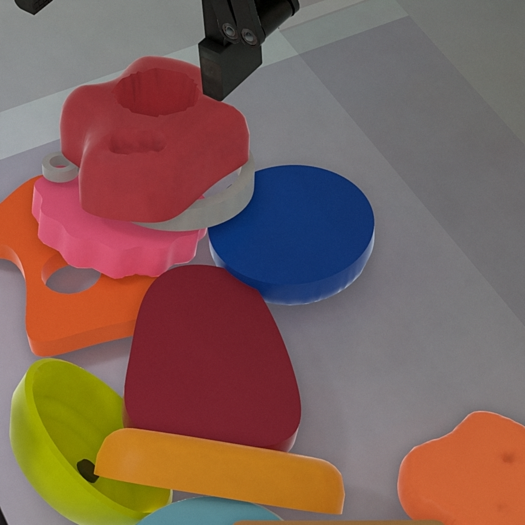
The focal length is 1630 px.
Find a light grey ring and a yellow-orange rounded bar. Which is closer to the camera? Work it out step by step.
Light grey ring: at (224, 202), depth ≈ 48.1 cm
Yellow-orange rounded bar: at (291, 479), depth ≈ 41.2 cm
Comparison: 41.2 < 48.1
Closer to the camera: yellow-orange rounded bar
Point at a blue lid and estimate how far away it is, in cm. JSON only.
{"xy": [318, 250], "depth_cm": 48.2}
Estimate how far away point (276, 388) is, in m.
0.450
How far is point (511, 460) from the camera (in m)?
0.434
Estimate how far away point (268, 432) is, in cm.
43.8
